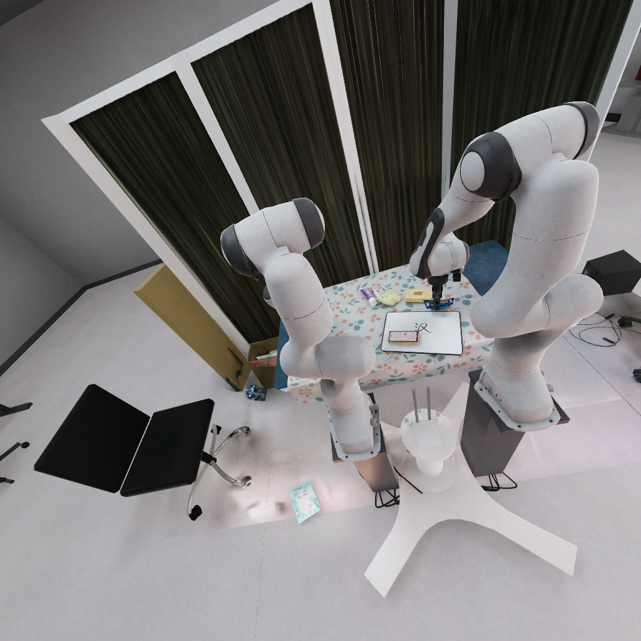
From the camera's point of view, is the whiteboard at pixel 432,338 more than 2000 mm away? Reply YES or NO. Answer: NO
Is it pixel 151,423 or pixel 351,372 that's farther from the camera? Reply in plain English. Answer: It's pixel 151,423.
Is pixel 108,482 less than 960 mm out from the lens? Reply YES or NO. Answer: NO
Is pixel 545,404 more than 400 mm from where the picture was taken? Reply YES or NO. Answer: YES
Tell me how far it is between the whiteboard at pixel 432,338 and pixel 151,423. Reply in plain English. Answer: roughly 1657 mm
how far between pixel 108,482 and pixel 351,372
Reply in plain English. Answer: Straight line: 1493 mm.
